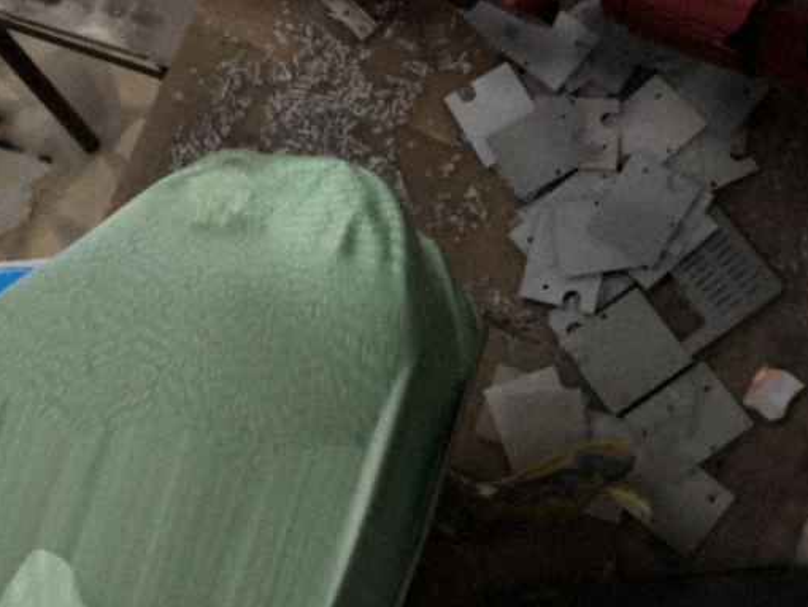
Which is farther from the spot the photo was taken from, the square plate at (631,328) or the small grey-topped stand at (40,89)? Answer: The small grey-topped stand
Estimate the true distance between the plate at (600,256) and the square plate at (631,328). Answer in m. Answer: 0.06 m
What's the depth of the plate at (600,256) in this frame? Answer in m. Answer: 1.35 m
Looking at the picture, what's the actual width of the square plate at (631,328)? Answer in m. Answer: 0.07 m
